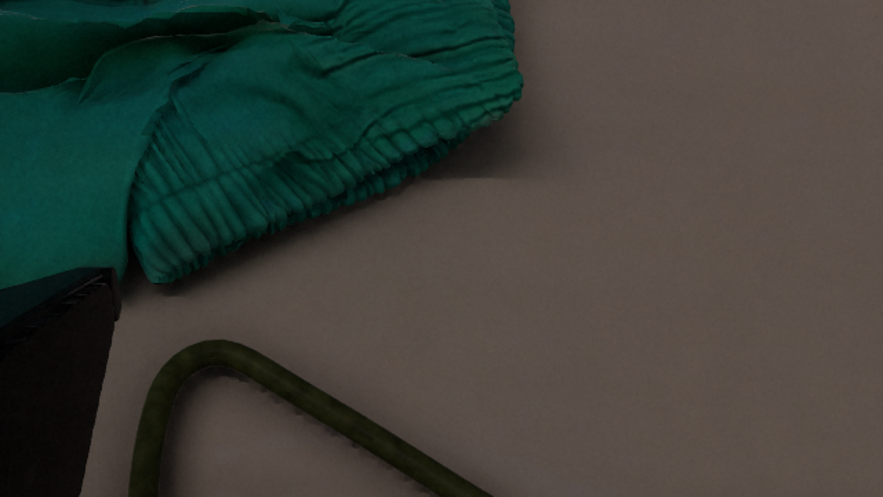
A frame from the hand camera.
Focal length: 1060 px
How far ahead, along the approach direction, is the olive green hanger at <438, 479> from the gripper fingers?
a) 4.5cm
b) 2.4cm
Answer: b)
Looking at this photo, what's the depth of pixel <720, 211>?
a) 43.3cm
b) 20.2cm
Answer: b)
How far must you still advance to be level with pixel <335, 445>?
a) 2.0cm
b) 3.1cm
Answer: b)
Sideways adjustment for pixel <335, 445>?
a) left 2.5cm
b) right 2.5cm
Answer: a)
how far is the olive green hanger at <438, 479> off the gripper centerline, left or right, in centimeters?
Answer: left 1.0cm
